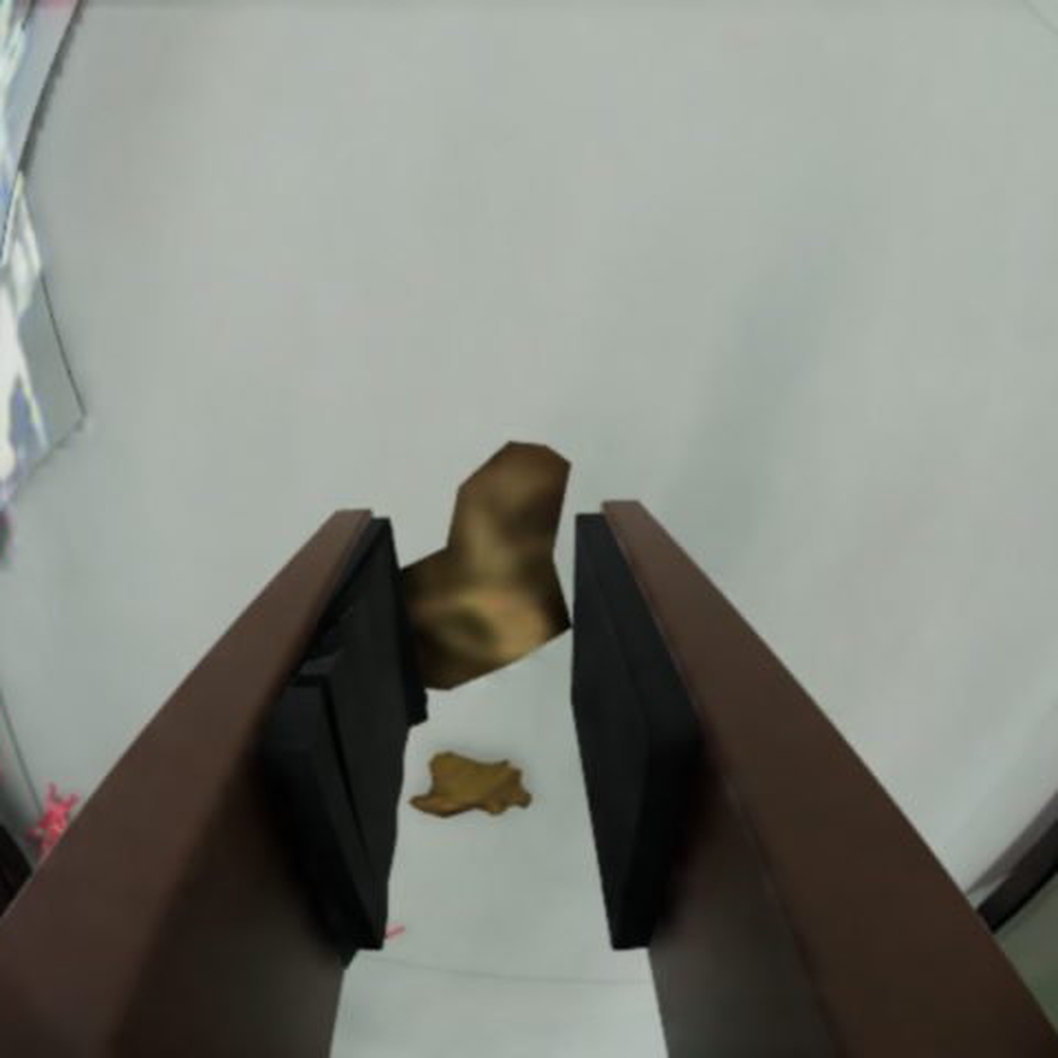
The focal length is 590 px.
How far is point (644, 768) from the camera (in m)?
0.031
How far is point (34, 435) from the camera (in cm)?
17.0
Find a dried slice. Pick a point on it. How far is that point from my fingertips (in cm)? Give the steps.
Where the fingertips would meet: pixel (491, 617), depth: about 6.7 cm
Dried slice: pixel (516, 598), depth: about 7.1 cm
Forward = object depth - fingertip depth = 7.1 - 6.7 = 0.4 cm
Right of the fingertips: about 0.3 cm
Down from the fingertips: about -0.2 cm
Total distance = sqrt(forward^2 + right^2 + down^2) = sqrt(0.4^2 + 0.3^2 + (-0.2)^2) = 0.5 cm
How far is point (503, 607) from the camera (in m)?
0.071
